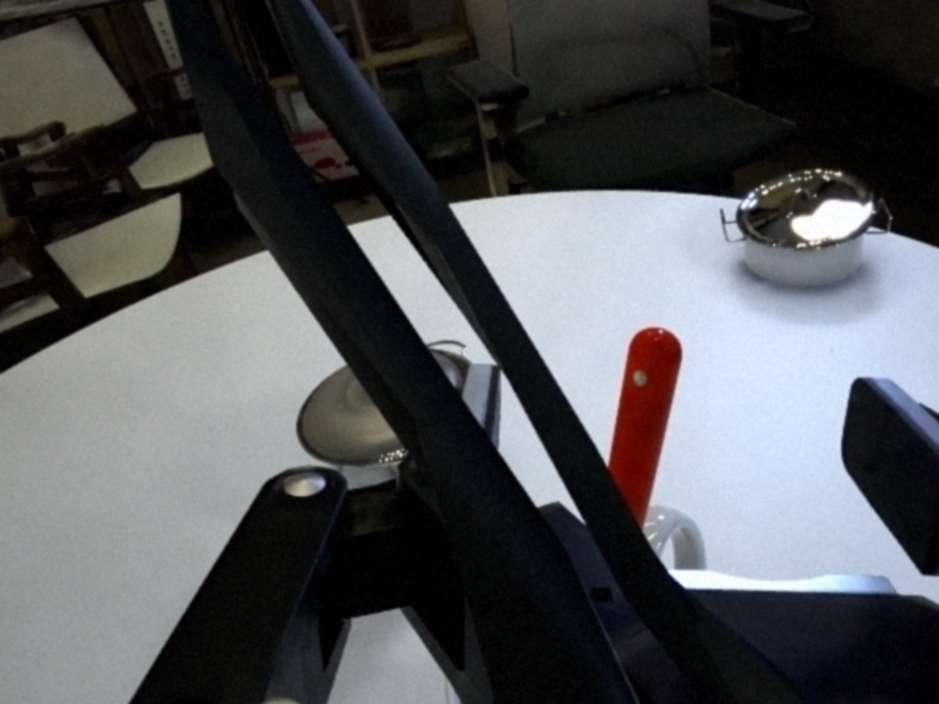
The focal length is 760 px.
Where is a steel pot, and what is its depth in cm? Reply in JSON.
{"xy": [797, 273], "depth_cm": 56.2}
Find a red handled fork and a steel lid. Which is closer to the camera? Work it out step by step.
Red handled fork: at (651, 392), depth ≈ 24.4 cm
Steel lid: at (788, 203), depth ≈ 58.5 cm
Depths: 24.4 < 58.5
Answer: red handled fork
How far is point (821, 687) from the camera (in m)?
0.079
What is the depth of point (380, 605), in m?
0.109
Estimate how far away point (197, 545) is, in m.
0.435
